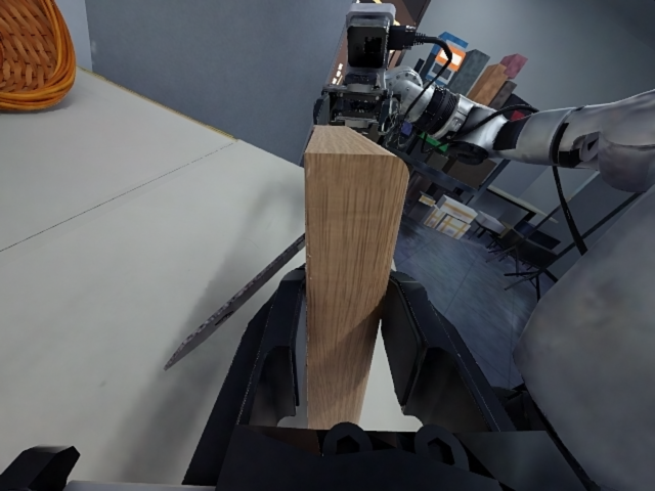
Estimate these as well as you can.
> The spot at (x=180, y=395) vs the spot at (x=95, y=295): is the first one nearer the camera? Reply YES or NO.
YES
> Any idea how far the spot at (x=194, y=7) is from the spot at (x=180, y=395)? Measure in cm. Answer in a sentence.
The 3D distance between the spot at (x=194, y=7) and the spot at (x=180, y=395) comes to 89.1 cm.
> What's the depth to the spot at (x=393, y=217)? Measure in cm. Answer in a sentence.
The camera is separated from the spot at (x=393, y=217) by 6.3 cm.
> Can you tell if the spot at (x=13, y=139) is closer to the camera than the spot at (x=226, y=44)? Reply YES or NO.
YES
